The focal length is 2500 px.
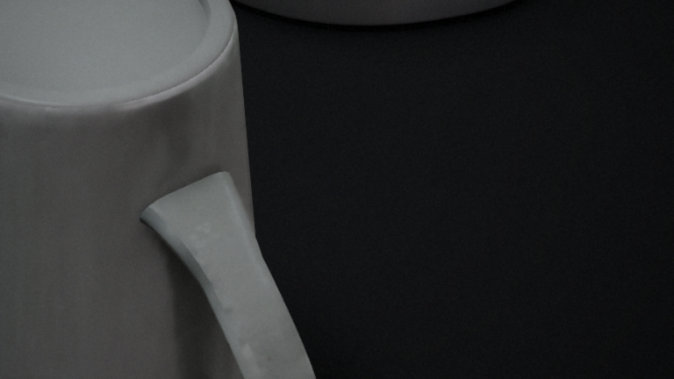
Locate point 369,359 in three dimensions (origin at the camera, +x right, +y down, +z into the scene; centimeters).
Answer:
(0.9, 4.4, 65.2)

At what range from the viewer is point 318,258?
2.255ft

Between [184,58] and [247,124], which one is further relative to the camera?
[247,124]

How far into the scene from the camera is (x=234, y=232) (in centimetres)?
53.7

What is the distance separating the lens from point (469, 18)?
2.600 ft

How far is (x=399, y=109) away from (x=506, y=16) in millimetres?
65

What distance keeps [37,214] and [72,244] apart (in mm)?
10

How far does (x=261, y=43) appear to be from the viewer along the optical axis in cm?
77.8

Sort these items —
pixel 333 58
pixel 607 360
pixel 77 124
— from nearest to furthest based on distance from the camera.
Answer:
pixel 77 124
pixel 607 360
pixel 333 58

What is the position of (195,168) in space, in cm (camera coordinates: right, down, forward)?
(-3.0, -0.4, 53.7)

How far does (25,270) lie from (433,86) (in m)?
0.246

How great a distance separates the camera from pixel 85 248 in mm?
535

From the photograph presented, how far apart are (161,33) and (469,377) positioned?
151mm

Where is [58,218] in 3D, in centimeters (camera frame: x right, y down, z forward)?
(-5.9, 0.6, 53.0)

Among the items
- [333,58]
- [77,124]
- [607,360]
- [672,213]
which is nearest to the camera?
[77,124]

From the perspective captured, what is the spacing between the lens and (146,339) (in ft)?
1.807

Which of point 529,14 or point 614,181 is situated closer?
point 614,181

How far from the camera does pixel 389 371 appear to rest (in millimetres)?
648

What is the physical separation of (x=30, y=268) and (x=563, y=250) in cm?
20.1

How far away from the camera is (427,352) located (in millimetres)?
655

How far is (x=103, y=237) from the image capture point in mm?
534
